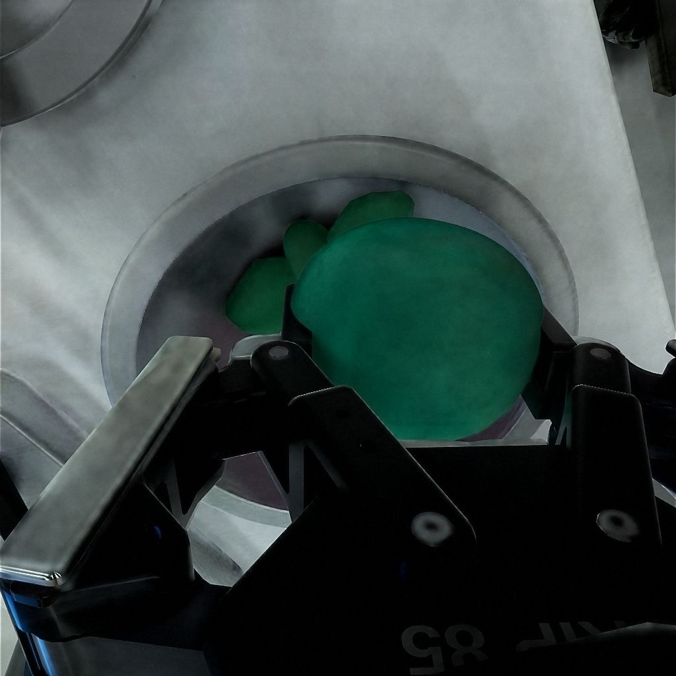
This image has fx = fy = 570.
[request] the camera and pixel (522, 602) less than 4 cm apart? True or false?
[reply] false
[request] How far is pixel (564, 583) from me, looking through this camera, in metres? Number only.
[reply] 0.08
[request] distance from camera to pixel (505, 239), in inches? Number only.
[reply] 8
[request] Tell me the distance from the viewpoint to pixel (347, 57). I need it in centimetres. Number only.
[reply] 15
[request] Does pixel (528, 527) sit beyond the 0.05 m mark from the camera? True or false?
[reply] true
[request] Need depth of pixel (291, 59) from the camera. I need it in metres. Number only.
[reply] 0.15
